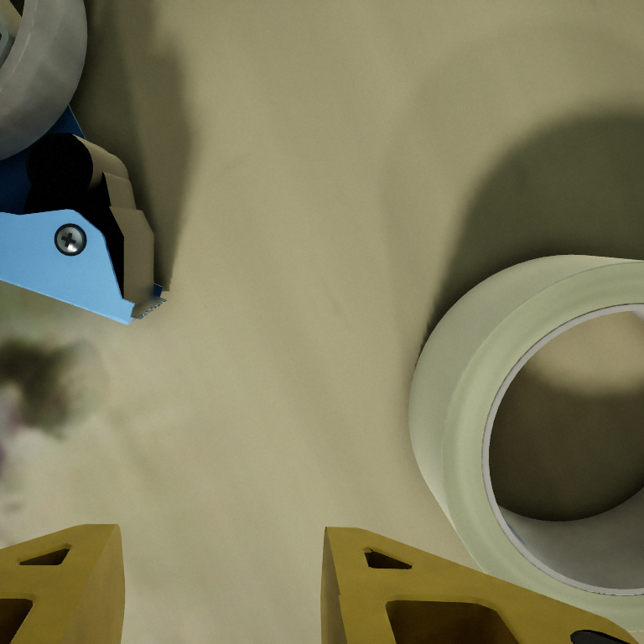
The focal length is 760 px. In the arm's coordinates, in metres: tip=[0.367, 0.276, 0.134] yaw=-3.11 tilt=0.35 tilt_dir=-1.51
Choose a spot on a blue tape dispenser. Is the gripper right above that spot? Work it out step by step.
Blue tape dispenser: at (32, 204)
Going straight down, the gripper lands at: (251, 352)
Offset right in the image ≈ -0.059 m
Offset up in the image ≈ 0.046 m
Image right, in the arm's axes = (cos(yaw), sin(yaw)) = (cos(-3.11), sin(-3.11)) = (-1.000, -0.032)
Image up, in the arm's axes = (-sin(yaw), cos(yaw)) = (0.032, -1.000)
Move = offset right × image right + offset up × image up = -0.059 × (-1.000, -0.032) + 0.046 × (0.032, -1.000) = (0.060, -0.044) m
Target = tip + move = (0.367, 0.276) + (0.060, -0.044) = (0.427, 0.232) m
Distance to move = √(0.060² + (-0.044)²) = 0.074 m
Lined up (within 0.02 m)? 0.074 ≥ 0.02, so no
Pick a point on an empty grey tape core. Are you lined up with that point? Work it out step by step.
Empty grey tape core: at (6, 114)
Going straight down, the gripper lands at: (251, 352)
Offset right in the image ≈ -0.066 m
Offset up in the image ≈ 0.069 m
Image right, in the arm's axes = (cos(yaw), sin(yaw)) = (cos(-3.11), sin(-3.11)) = (-1.000, -0.032)
Image up, in the arm's axes = (-sin(yaw), cos(yaw)) = (0.032, -1.000)
Move = offset right × image right + offset up × image up = -0.066 × (-1.000, -0.032) + 0.069 × (0.032, -1.000) = (0.068, -0.067) m
Target = tip + move = (0.367, 0.276) + (0.068, -0.067) = (0.435, 0.209) m
Distance to move = √(0.068² + (-0.067)²) = 0.095 m
Lined up (within 0.02 m)? 0.095 ≥ 0.02, so no
